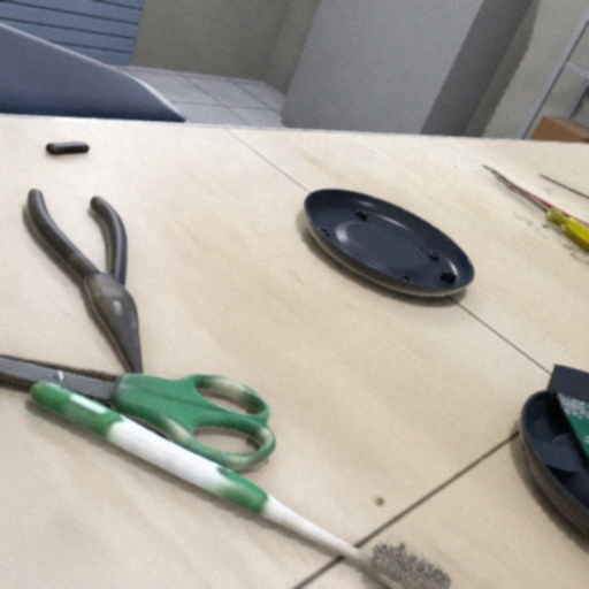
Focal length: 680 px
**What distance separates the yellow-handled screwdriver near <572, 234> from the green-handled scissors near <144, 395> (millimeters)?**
614 mm

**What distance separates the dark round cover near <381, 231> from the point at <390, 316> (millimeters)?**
130 mm

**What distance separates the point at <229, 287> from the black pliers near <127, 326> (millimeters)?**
97 mm

